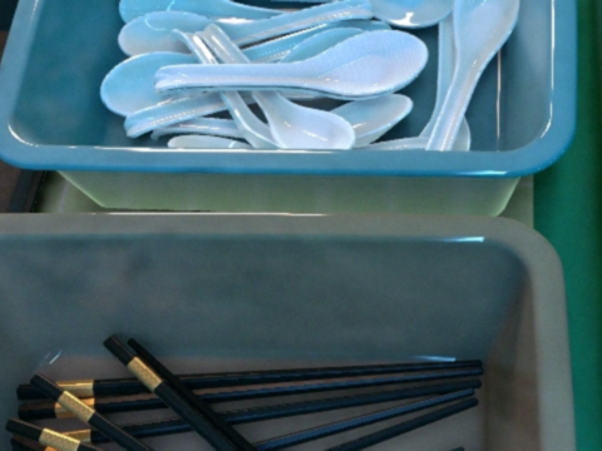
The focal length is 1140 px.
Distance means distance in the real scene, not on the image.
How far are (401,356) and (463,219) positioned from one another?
0.10 meters

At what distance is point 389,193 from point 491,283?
0.09 metres

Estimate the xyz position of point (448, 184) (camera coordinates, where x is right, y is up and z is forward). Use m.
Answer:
(0.077, 0.021, 0.596)

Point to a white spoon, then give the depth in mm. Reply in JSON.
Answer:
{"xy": [365, 55], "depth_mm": 676}

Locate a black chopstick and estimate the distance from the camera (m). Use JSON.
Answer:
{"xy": [193, 422], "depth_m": 0.570}

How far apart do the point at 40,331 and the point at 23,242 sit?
6.7 centimetres

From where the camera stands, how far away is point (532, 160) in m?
0.55

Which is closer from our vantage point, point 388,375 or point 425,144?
point 388,375

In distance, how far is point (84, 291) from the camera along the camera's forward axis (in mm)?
585

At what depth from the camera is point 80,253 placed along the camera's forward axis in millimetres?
564

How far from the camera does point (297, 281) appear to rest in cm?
56.4

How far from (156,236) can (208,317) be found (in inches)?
2.44

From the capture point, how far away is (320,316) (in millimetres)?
581

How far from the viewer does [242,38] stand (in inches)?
28.49

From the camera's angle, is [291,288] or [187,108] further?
[187,108]

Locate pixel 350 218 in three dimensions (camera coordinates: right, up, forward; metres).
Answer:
(0.024, 0.003, 0.543)

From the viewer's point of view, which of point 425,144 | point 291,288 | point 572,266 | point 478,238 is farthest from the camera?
point 425,144

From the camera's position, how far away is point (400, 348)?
594 millimetres

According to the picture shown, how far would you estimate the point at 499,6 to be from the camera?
27.05 inches
